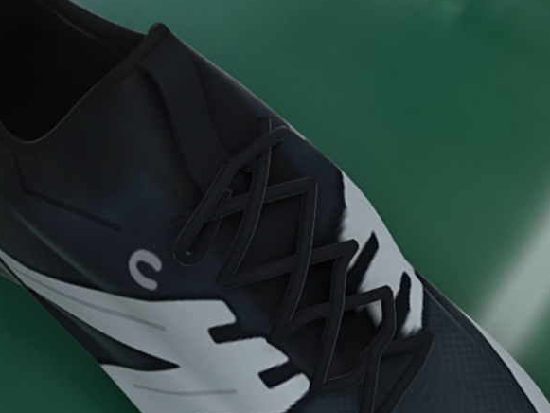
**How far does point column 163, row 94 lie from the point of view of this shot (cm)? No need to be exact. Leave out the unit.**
20

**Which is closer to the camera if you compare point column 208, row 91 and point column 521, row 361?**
point column 208, row 91

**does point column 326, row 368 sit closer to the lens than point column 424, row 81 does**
Yes

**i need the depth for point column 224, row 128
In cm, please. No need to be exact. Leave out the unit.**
22

